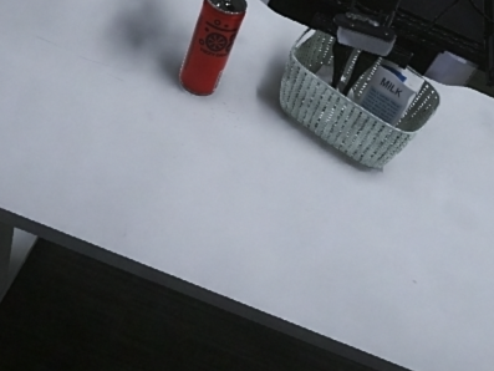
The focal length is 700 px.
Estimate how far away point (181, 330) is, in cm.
157.1
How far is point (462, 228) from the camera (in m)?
0.967
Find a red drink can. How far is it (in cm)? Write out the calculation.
Position in the image: (223, 20)
Edge pixels: (191, 34), (232, 48)
Size in the image = sqrt((232 - 191)^2 + (48 - 34)^2) = 43 px
Real size: about 5.7 cm
Depth = focal length * real size / size in the image = 700 * 5.7 / 43 = 92.8 cm
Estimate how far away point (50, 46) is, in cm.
94.2
